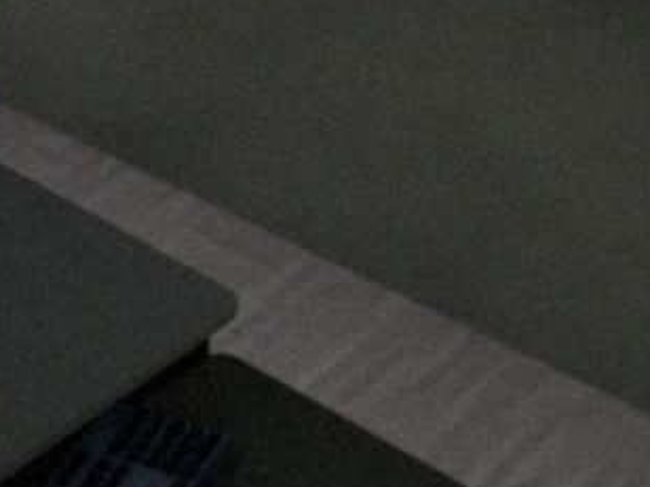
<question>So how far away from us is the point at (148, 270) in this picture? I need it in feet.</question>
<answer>11.7</answer>
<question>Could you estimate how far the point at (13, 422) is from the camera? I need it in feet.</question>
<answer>11.0</answer>
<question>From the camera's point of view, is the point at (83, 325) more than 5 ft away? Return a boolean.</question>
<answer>true</answer>
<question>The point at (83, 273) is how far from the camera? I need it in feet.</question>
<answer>11.6</answer>
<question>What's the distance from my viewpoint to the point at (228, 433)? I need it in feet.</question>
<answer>11.4</answer>
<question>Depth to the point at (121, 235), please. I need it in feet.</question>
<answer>11.8</answer>
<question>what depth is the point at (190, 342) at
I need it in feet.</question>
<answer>11.4</answer>
